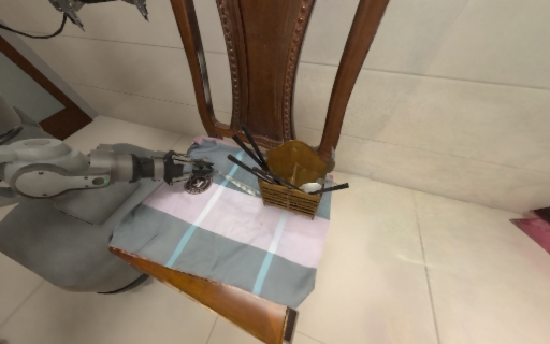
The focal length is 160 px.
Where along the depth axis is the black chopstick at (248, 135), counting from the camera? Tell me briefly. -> Approximately 11.6 in.
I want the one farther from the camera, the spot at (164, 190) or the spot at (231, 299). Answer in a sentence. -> The spot at (164, 190) is more distant.
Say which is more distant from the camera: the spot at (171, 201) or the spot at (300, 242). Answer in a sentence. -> It would be the spot at (171, 201).
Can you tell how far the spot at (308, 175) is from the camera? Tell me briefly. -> 15.3 in.
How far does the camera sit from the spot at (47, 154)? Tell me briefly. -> Looks like 10.5 in.
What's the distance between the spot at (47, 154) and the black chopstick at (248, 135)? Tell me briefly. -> Approximately 12.9 in.
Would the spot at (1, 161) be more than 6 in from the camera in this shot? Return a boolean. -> True
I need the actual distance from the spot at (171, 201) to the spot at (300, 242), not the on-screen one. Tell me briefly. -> Approximately 14.6 in.
